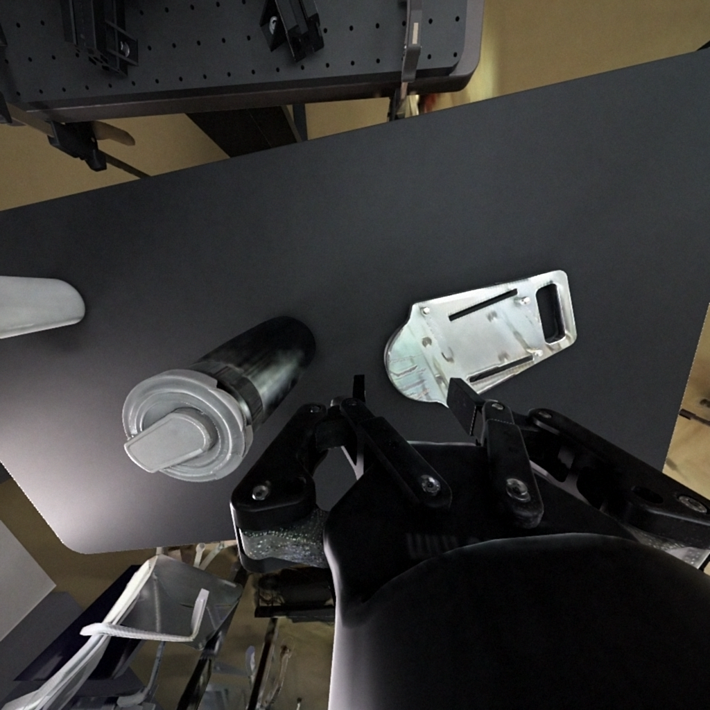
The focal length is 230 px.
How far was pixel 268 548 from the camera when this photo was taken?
0.222ft

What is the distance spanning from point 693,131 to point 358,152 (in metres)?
0.41

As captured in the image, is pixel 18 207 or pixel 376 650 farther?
pixel 18 207

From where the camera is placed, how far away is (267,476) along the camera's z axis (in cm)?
7.4

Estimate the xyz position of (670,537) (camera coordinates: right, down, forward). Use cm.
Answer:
(8.7, 5.0, 6.4)

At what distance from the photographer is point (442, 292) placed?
35.2 centimetres

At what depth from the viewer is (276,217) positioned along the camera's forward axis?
1.076 feet

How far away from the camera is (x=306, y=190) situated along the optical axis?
317 millimetres

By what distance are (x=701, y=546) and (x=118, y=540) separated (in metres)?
0.88

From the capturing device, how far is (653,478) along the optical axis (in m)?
0.07

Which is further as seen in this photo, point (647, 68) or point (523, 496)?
point (647, 68)

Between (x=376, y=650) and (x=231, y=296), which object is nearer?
(x=376, y=650)

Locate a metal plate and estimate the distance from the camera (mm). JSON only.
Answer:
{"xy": [513, 317], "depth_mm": 341}

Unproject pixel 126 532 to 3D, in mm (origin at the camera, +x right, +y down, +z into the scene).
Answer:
(-521, 405, 531)

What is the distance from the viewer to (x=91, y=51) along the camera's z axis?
0.26 metres

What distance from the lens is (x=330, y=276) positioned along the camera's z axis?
0.35 m

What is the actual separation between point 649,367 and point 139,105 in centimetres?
84.7

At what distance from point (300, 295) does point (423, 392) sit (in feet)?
0.82

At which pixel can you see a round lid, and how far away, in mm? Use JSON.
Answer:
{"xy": [216, 438], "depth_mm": 161}
